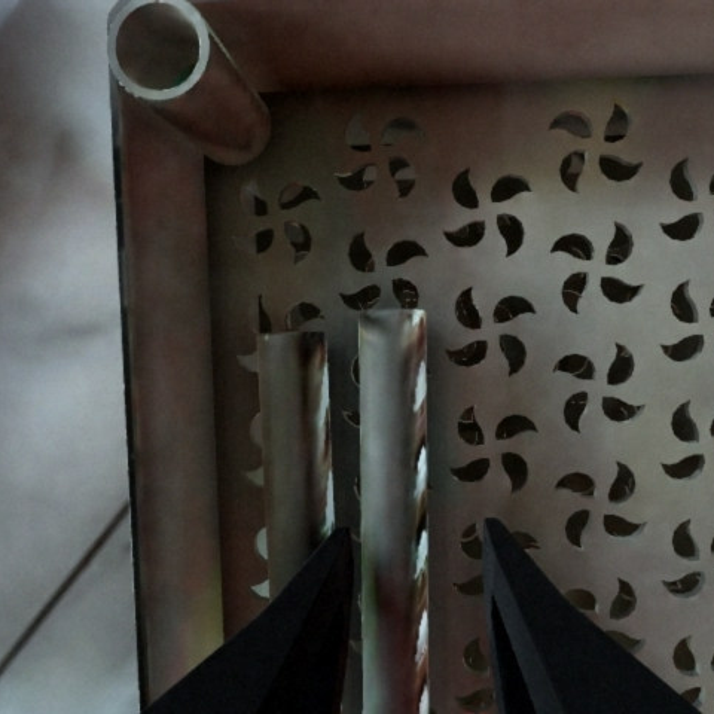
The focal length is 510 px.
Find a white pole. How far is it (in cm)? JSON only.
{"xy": [399, 560], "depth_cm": 10.9}
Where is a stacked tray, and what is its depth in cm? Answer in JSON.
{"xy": [271, 85], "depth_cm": 11.8}
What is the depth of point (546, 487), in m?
0.123
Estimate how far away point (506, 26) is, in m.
0.098
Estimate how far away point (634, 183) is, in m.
0.119
